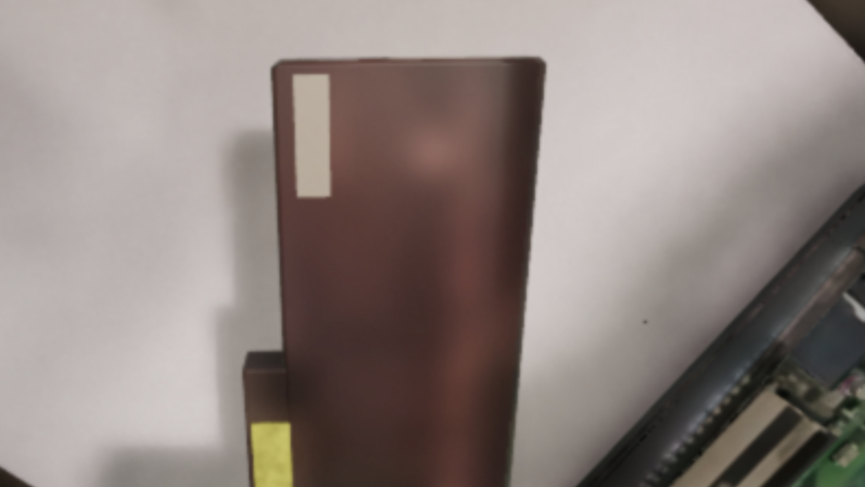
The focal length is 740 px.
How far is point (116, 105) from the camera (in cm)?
23.1
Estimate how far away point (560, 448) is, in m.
0.28
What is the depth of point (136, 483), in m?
0.27
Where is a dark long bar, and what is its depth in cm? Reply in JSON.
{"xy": [448, 191], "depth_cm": 12.3}
